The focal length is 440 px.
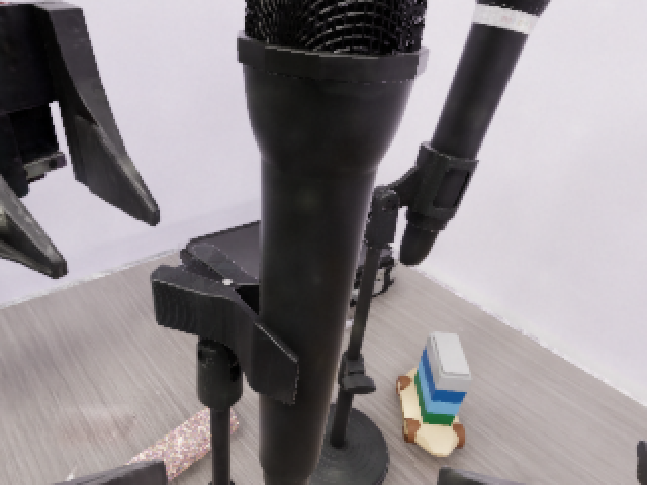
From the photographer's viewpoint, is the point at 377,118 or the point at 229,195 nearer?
the point at 377,118

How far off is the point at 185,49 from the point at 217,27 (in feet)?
0.224

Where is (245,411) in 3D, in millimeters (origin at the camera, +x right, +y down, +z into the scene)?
(-93, 200, 494)

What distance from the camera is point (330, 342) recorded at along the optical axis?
0.512ft

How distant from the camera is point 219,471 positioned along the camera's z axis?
0.246 m

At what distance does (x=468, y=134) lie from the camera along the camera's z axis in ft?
0.979

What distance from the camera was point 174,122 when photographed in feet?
2.489

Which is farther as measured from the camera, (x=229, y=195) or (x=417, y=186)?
(x=229, y=195)

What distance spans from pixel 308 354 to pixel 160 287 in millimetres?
69

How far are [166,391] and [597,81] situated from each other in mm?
630

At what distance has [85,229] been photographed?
2.372 feet

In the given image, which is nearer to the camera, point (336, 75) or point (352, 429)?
point (336, 75)

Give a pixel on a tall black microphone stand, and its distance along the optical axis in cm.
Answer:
[336, 481], 41.4 cm

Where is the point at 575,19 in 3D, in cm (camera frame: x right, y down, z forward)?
(29.0, -25.6, 56.3)

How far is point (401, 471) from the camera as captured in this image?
1.485 ft

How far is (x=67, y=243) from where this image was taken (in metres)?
0.710

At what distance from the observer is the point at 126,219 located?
2.518ft

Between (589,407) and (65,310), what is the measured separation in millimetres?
718
